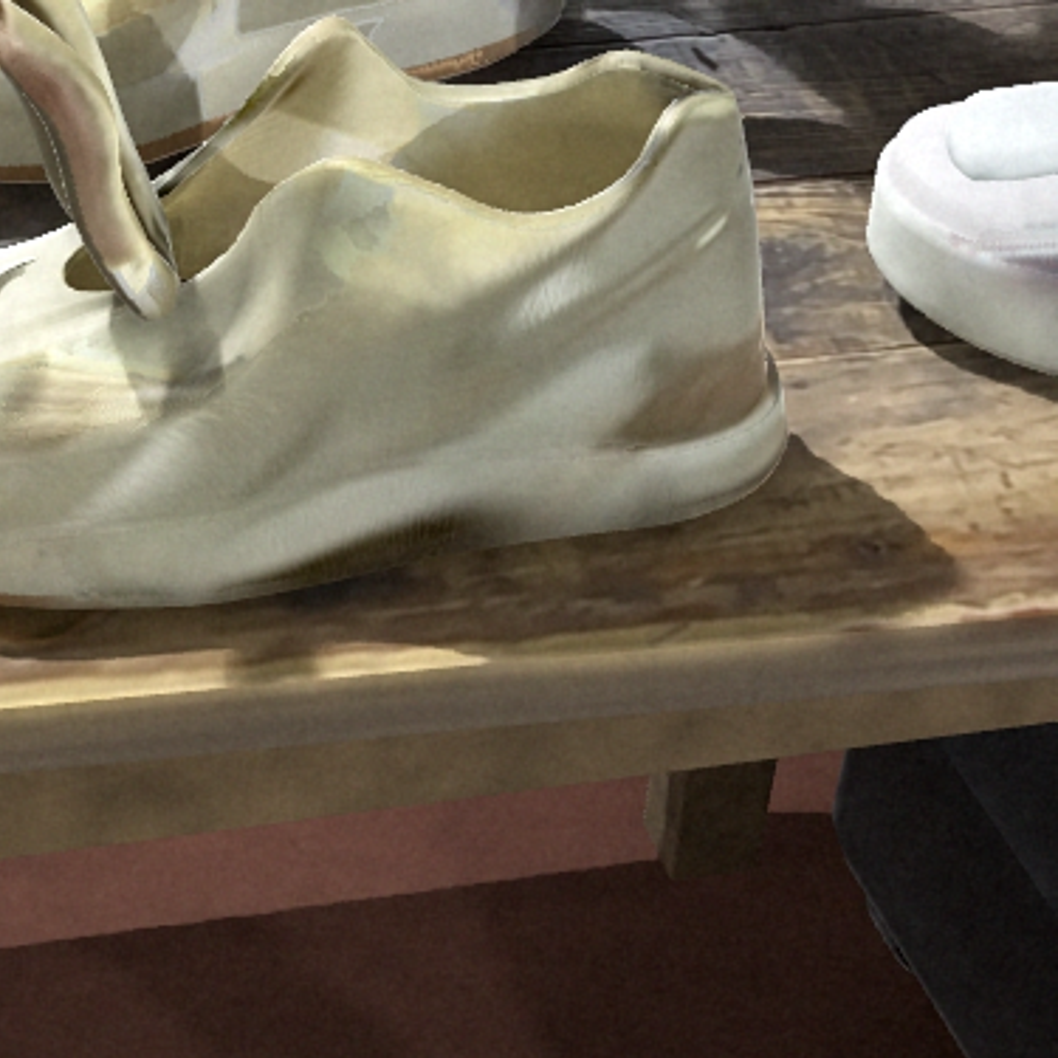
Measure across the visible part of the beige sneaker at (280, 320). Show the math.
True span ≈ 14.8 cm
Endpoints: (280, 54), (280, 591)
Span in the image = 591 - 54 = 537 px
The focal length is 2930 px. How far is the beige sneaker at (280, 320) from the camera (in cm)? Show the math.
Distance from the camera = focal length * true span / span in the image = 2930 * 14.8 / 537 = 80.8 cm
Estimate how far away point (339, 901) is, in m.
1.965
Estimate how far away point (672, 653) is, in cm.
79.2
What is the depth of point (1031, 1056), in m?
1.627
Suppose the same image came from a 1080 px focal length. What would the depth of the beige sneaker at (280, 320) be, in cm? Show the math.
Distance from the camera = focal length * true span / span in the image = 1080 * 14.8 / 537 = 29.8 cm
